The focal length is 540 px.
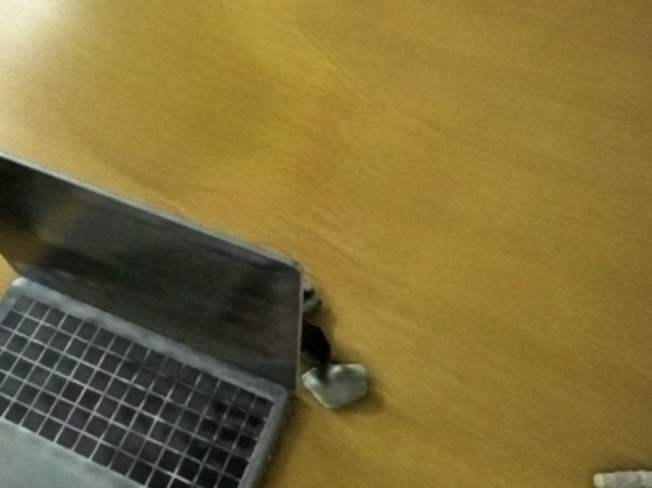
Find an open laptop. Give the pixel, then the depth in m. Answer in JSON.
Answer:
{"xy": [124, 393], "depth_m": 0.487}

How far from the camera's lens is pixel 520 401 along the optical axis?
498mm

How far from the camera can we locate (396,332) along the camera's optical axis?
0.526 meters

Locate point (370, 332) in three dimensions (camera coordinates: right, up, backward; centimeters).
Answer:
(4.3, -8.6, -52.6)

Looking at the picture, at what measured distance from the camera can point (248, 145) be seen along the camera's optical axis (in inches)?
24.51

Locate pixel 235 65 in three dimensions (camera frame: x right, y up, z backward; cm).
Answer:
(-11.3, 22.1, -67.6)

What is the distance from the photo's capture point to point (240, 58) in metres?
0.681

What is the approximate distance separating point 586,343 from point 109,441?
451 mm

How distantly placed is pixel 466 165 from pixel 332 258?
0.187m

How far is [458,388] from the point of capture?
50.3 cm

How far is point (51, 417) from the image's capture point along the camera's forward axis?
477 millimetres

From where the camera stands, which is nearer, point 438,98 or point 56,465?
point 56,465

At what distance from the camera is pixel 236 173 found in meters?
0.606

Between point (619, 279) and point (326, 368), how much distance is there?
31.0 cm

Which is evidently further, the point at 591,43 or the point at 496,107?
the point at 591,43

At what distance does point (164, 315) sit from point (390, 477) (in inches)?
9.54

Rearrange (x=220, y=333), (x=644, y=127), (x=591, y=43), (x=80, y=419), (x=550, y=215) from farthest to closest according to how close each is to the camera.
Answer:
(x=591, y=43) > (x=644, y=127) > (x=550, y=215) > (x=80, y=419) > (x=220, y=333)

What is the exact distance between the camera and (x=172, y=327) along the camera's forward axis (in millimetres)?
479
